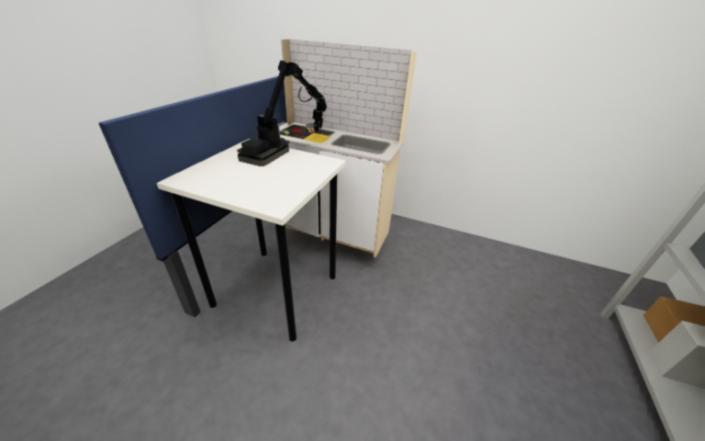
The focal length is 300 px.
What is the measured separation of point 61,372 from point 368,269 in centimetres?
150.7

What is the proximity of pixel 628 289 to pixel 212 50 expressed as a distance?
9.936 ft

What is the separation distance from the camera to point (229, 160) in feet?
4.468

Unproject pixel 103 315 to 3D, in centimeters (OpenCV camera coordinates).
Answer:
(-125.8, 48.0, 152.4)

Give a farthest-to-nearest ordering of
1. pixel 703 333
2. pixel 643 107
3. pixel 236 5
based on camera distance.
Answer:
1. pixel 236 5
2. pixel 643 107
3. pixel 703 333

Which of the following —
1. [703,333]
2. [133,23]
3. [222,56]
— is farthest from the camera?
[222,56]

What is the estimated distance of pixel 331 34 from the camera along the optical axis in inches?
74.38

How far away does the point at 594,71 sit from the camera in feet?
4.961

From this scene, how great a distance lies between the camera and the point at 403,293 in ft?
5.688

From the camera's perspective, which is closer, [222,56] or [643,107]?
[643,107]

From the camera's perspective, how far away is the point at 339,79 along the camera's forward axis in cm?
161.0

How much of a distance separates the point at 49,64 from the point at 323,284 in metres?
1.746

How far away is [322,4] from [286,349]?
1956 mm

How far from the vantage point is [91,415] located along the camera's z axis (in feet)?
3.799

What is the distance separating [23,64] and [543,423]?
273.9cm

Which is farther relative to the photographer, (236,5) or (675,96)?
(236,5)

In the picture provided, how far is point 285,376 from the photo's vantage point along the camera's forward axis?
1.315 m

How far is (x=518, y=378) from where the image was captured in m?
1.352

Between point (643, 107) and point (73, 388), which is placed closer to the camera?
point (73, 388)

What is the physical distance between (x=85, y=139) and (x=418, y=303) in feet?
6.762

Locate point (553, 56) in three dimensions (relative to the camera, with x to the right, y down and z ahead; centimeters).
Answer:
(102.6, -83.8, 154.3)

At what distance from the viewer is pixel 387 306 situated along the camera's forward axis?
1653 mm

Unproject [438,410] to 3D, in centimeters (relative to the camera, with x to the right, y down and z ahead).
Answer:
(35.0, 77.3, 123.0)
